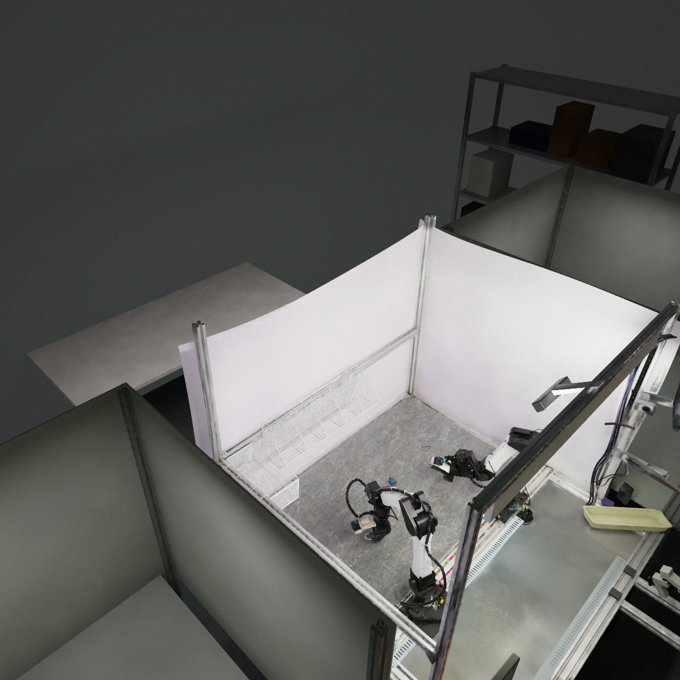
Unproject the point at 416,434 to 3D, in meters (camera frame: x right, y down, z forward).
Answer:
(0.370, 0.460, 2.867)

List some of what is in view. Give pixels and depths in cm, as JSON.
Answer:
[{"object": "white mesh basket", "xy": [298, 487], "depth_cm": 216.7}, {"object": "pale yellow tub", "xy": [616, 519], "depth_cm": 246.7}]

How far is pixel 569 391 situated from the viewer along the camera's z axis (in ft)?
5.513

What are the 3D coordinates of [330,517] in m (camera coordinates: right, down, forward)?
(-0.039, 0.739, 2.467)

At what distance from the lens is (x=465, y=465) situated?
2.451 m

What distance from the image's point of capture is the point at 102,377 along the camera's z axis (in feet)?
10.586

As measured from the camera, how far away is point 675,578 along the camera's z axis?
2052 millimetres

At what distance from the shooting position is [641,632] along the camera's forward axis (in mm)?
2866

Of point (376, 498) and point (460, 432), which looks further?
point (460, 432)

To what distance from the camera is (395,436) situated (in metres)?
2.852

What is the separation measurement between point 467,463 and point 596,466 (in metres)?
0.557

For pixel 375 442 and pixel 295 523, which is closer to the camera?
pixel 295 523

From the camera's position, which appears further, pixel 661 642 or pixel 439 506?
pixel 661 642

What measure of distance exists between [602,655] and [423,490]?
1.208m

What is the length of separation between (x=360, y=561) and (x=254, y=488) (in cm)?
55.0

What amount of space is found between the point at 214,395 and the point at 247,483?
34.5cm

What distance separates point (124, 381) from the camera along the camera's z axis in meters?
3.203

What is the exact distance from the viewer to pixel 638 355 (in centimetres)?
186.9
